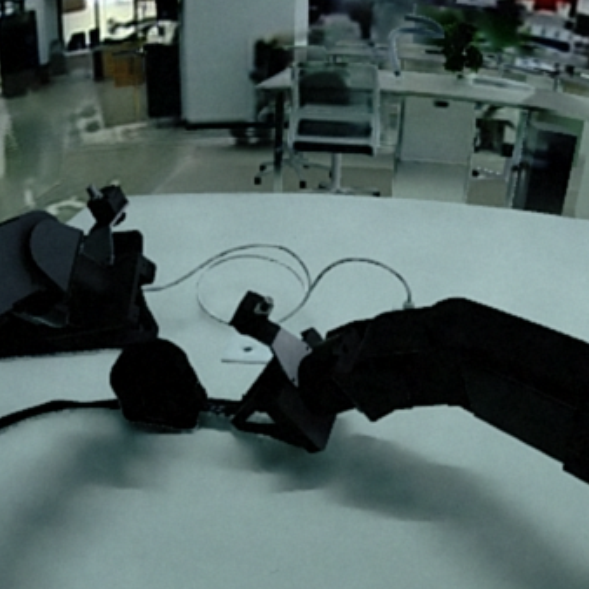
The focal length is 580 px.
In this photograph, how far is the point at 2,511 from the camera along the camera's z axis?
466 millimetres

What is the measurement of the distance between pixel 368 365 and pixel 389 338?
1.02 inches

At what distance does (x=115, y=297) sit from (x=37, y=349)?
12.11 inches

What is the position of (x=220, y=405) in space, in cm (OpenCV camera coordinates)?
(-7.5, 10.9, 56.8)

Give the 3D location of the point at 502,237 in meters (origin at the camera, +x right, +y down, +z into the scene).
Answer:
(0.378, -0.116, 1.017)

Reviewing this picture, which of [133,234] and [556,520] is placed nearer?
[556,520]

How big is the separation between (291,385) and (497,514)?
0.692 feet

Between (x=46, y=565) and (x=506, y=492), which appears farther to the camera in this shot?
(x=506, y=492)

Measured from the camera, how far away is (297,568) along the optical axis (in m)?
0.41

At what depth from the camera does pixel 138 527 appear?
1.473ft

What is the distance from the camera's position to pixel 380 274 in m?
0.86

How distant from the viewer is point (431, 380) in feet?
1.37

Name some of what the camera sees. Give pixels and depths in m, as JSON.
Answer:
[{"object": "black tape measure", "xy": [154, 366], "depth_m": 0.530}]

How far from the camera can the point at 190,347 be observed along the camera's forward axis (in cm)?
69.5

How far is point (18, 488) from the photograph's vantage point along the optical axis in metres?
0.49

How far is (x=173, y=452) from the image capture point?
1.743 feet

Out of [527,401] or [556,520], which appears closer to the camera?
[527,401]

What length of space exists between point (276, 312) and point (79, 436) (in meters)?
0.31
